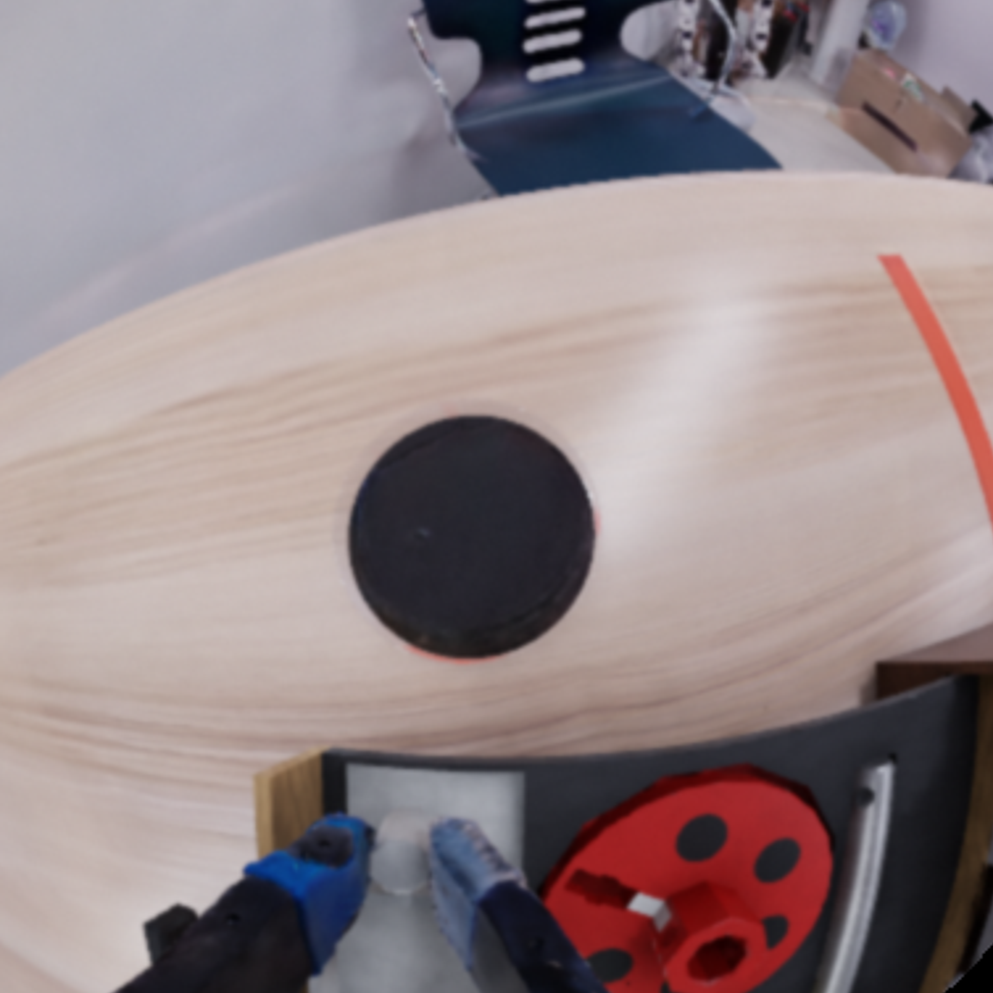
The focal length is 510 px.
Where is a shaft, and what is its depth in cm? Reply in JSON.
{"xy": [867, 841], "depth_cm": 6.7}
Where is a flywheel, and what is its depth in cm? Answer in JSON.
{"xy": [694, 917], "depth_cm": 6.4}
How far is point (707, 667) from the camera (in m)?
0.140
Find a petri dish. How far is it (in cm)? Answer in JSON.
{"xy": [417, 512], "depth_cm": 17.3}
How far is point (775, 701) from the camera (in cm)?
13.1
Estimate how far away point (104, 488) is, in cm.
20.4
